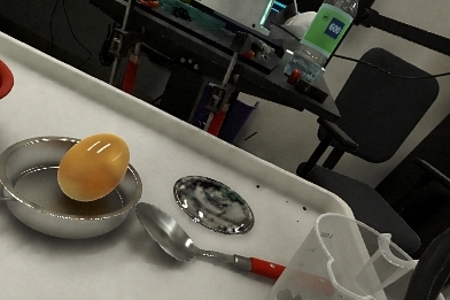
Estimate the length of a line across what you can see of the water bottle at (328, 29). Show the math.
Real size ~ 6.3 cm
Opposite edges: (312, 20), (341, 37)
Size in pixels = sqrt((341 - 312)**2 + (37 - 20)**2) = 34 px
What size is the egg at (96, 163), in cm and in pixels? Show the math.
Real size ~ 6.0 cm
Opposite edges: (66, 194), (121, 139)
Size in pixels = sqrt((121 - 66)**2 + (194 - 139)**2) = 78 px
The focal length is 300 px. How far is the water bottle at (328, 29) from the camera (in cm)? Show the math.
Depth = focal length * real size / size in pixels = 300 * 6.3 / 34 = 55.6 cm
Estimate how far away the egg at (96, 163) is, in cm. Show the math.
Depth = focal length * real size / size in pixels = 300 * 6.0 / 78 = 23.1 cm
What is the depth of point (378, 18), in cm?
72.9
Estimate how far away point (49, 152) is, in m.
0.251
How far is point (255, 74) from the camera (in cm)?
49.9
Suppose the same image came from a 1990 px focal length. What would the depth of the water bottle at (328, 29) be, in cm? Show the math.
Depth = focal length * real size / size in pixels = 1990 * 6.3 / 34 = 368.7 cm
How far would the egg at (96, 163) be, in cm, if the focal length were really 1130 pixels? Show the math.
Depth = focal length * real size / size in pixels = 1130 * 6.0 / 78 = 86.9 cm
